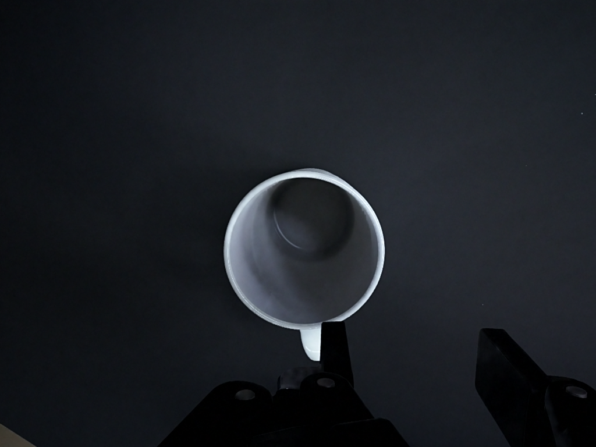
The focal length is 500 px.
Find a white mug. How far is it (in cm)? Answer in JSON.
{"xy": [333, 252], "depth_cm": 37.3}
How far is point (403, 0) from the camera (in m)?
0.351
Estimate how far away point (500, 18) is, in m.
0.350
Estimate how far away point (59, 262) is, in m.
0.398
